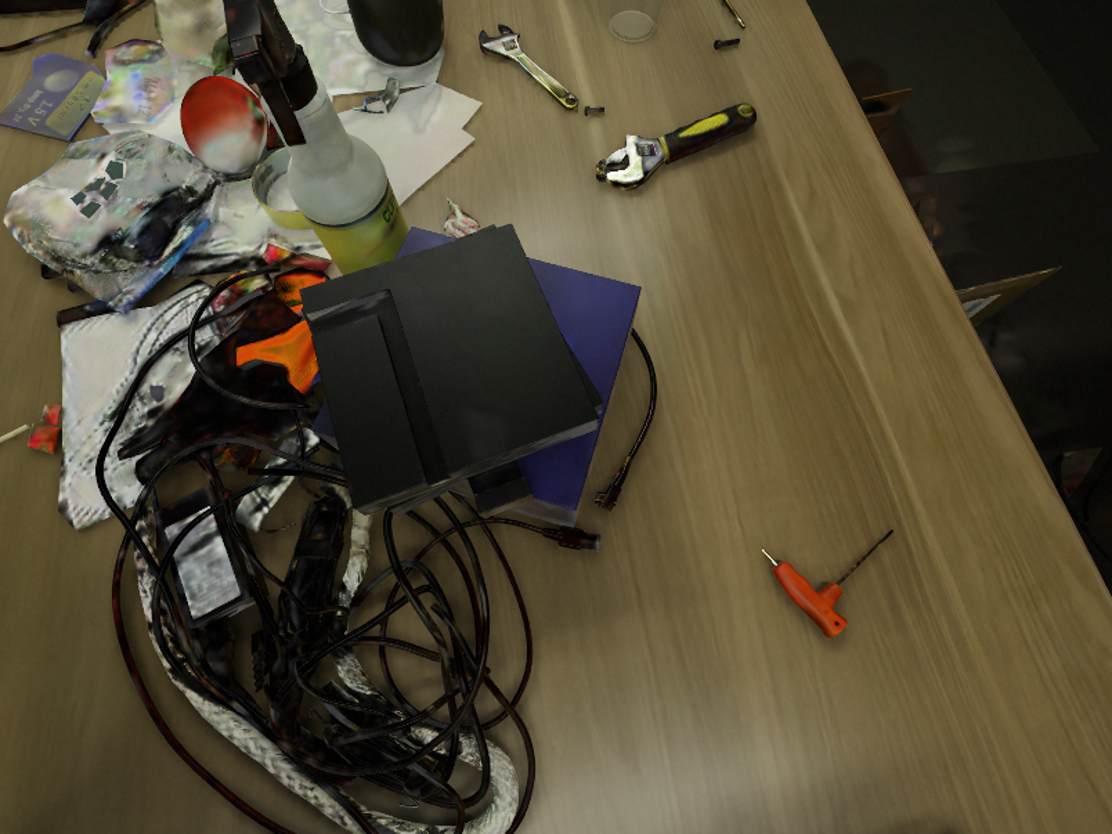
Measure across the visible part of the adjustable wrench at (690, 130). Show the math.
Physical size ≈ 17.5 cm
Endpoints: (597, 180), (745, 102)
Apparent size = √((745 - 597)² + (180 - 102)²) = 167 px
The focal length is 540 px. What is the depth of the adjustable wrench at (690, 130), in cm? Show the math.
Distance = focal length · physical size / apparent size = 540 · 17.5 / 167 = 56.6 cm
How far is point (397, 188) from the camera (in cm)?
52.8
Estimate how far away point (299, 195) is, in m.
0.365
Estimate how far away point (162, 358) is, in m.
0.459
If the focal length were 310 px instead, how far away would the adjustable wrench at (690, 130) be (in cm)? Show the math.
Distance = focal length · physical size / apparent size = 310 · 17.5 / 167 = 32.5 cm
